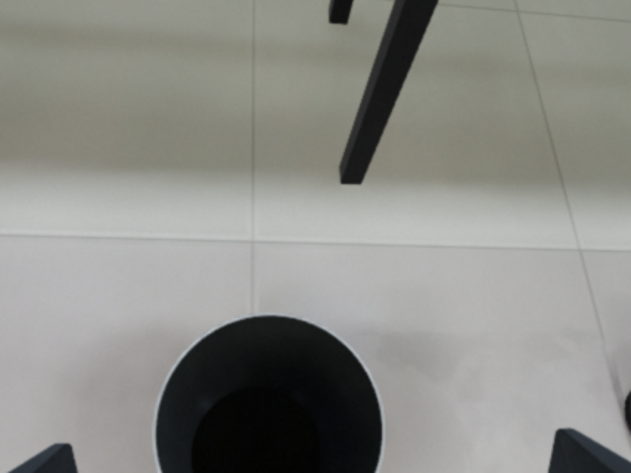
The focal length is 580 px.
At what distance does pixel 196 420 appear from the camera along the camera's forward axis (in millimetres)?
819

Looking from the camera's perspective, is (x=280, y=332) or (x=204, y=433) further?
(x=204, y=433)

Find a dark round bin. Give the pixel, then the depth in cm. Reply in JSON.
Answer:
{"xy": [242, 457], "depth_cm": 83.2}

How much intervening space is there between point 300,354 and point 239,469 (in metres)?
0.224

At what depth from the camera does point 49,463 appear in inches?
3.83

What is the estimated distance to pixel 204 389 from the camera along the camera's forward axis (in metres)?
0.766

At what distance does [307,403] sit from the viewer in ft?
2.793

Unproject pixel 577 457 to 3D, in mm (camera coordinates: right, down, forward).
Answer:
(43, 37, 95)

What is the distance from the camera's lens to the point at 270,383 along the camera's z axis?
0.863 metres

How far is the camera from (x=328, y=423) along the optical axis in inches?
31.77

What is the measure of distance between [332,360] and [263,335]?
0.089m

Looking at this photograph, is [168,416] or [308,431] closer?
[168,416]

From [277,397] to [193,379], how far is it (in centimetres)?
21.6

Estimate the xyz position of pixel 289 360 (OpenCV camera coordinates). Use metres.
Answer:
(-0.034, 0.166, 0.765)

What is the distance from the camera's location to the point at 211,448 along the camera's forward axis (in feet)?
2.727

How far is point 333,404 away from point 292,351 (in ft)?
0.321

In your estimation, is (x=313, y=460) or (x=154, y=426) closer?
(x=154, y=426)

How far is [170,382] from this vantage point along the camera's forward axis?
1.986 feet
